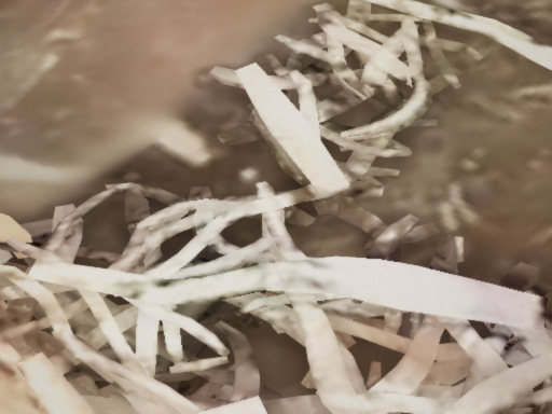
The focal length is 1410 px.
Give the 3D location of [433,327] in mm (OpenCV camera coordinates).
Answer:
(42, 32, 376)

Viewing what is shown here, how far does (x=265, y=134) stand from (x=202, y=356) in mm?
85

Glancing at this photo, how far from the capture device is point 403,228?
1.326 ft

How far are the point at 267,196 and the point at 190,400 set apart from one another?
8.2 cm

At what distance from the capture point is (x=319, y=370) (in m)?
0.362

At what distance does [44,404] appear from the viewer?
0.344 metres

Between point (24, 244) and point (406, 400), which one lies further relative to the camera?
point (24, 244)

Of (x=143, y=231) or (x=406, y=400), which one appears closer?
(x=406, y=400)

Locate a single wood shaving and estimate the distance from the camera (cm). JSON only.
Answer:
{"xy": [468, 22], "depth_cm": 47.2}

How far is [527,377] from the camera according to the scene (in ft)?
1.170

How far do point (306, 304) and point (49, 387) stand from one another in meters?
0.074

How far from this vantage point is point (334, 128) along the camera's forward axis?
1.450 ft

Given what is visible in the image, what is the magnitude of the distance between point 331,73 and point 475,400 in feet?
0.473

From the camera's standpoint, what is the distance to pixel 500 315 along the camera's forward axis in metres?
0.374

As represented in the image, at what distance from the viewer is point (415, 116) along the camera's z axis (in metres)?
0.438

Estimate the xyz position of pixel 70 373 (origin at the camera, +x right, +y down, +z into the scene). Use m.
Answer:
(-0.054, 0.043, 0.367)

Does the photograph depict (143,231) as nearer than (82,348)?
No

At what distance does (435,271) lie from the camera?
0.383 metres
